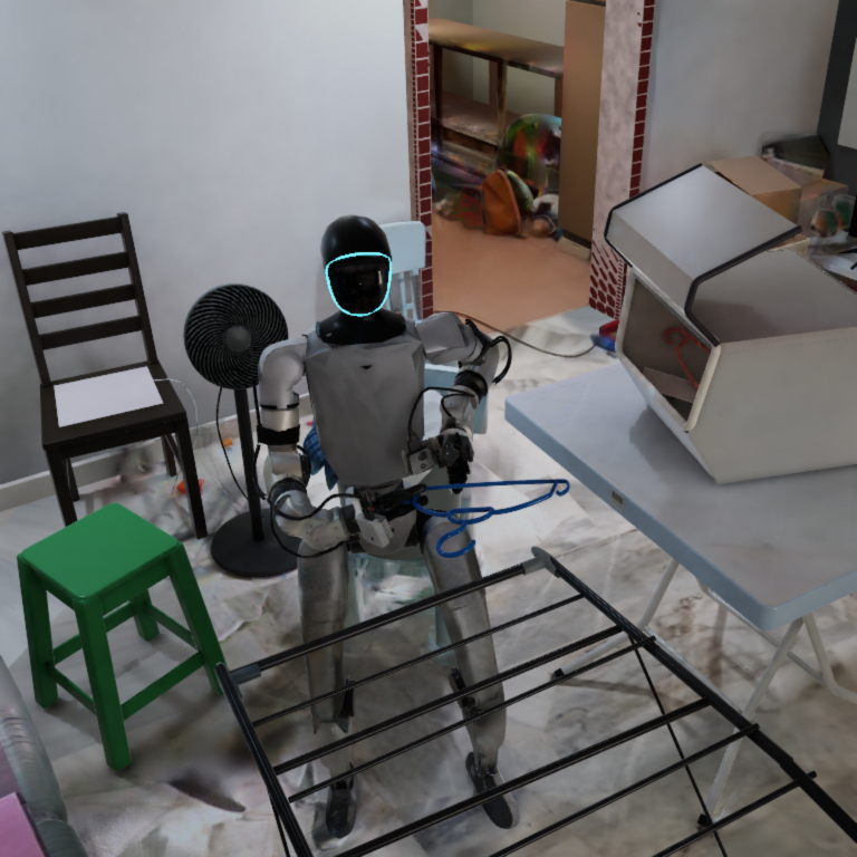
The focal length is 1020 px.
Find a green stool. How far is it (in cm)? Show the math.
Pixel: (105, 545)
Endpoints: (31, 667), (205, 604)
Size in pixels = sqrt((205 - 31)^2 + (667 - 604)^2) = 185 px
Actual size: about 44.3 cm
Distance from the camera = focal length * actual size / size in pixels = 1020 * 44.3 / 185 = 244.2 cm
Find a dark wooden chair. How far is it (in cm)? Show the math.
Pixel: (76, 427)
Endpoints: (40, 396), (165, 373)
Size in pixels = sqrt((165 - 40)^2 + (396 - 373)^2) = 127 px
Actual size: about 34.9 cm
Distance from the camera = focal length * actual size / size in pixels = 1020 * 34.9 / 127 = 280.3 cm
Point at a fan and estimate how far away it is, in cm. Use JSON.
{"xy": [219, 310], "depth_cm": 260.8}
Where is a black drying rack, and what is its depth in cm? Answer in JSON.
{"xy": [296, 836], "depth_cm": 107.4}
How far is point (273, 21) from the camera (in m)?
2.95
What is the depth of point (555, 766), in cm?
114.4
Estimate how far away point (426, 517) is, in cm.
194.3
